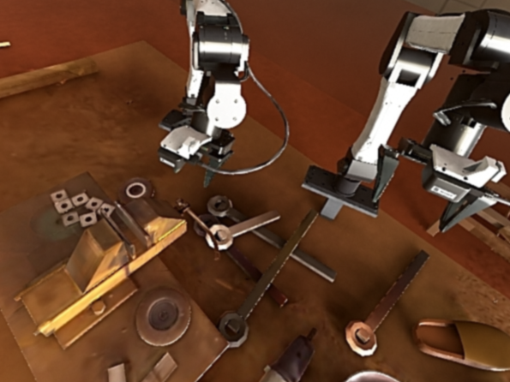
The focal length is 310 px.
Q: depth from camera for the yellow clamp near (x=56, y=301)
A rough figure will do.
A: ~22 inches
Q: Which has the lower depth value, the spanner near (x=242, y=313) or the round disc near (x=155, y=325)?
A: The round disc
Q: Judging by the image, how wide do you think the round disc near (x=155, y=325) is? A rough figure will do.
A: ~4 inches
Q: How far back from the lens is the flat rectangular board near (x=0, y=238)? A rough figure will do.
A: ~26 inches
